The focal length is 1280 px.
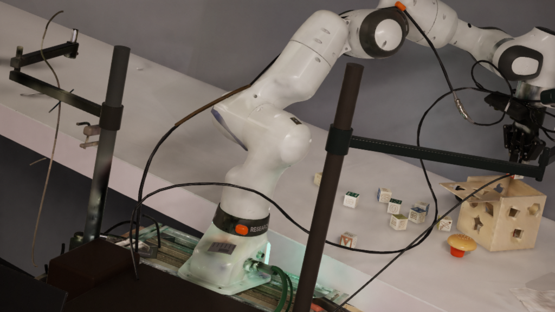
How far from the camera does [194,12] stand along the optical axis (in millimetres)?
4058

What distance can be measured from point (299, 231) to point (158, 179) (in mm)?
412

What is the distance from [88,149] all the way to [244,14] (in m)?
0.820

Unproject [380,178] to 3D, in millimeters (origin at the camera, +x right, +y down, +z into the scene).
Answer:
(279, 61, 3485)

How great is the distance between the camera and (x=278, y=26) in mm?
3862

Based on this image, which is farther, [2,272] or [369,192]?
[369,192]

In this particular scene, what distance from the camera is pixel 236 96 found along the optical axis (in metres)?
2.779

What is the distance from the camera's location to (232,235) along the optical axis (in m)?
2.783

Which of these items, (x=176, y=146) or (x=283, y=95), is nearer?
(x=283, y=95)

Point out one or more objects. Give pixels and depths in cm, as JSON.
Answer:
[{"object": "mushroom shaped toy", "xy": [457, 243], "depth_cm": 300.6}]

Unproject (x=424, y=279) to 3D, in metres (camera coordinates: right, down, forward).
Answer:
(0.331, 0.277, 2.883)

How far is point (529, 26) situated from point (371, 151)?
61.1 centimetres

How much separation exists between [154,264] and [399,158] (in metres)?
1.079

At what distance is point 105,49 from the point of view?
425.3cm

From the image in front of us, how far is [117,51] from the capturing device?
2644 millimetres

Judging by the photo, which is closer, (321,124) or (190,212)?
(190,212)

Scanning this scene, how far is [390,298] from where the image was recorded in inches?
111.19

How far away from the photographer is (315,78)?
2760mm
